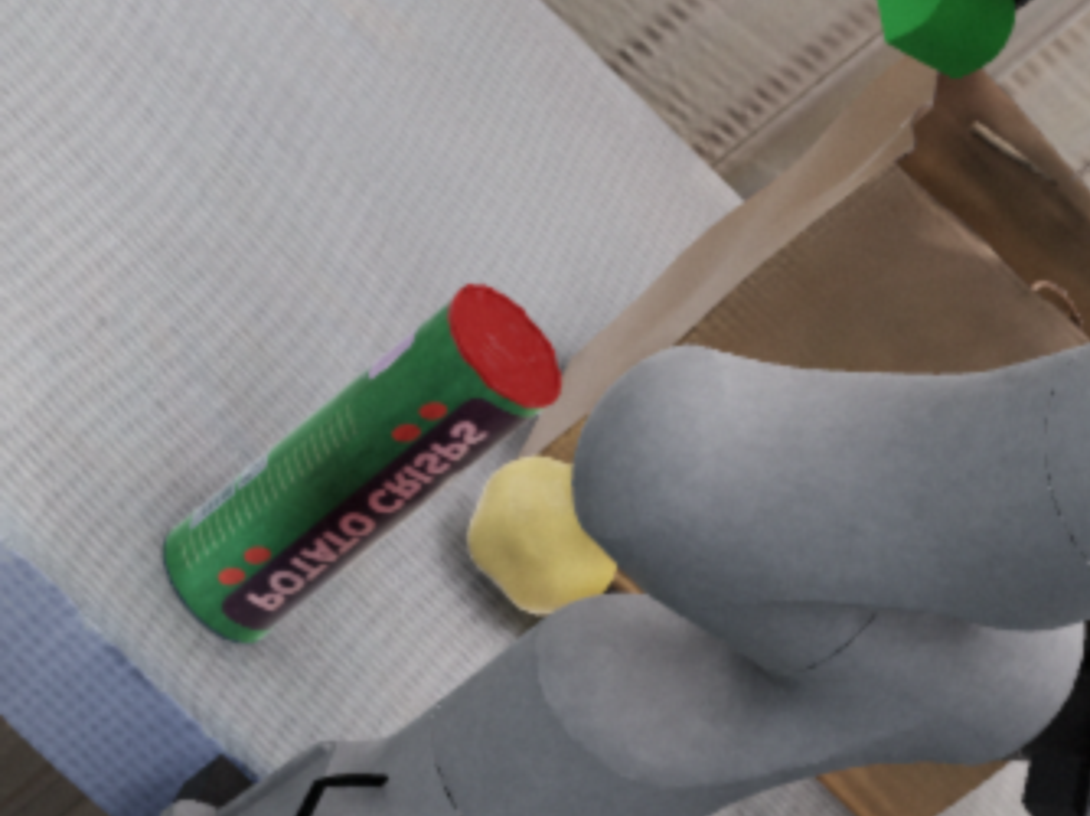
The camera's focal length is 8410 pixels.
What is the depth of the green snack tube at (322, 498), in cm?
396.2
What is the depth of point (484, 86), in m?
4.342
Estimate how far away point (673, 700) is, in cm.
361.5
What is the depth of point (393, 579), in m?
4.010
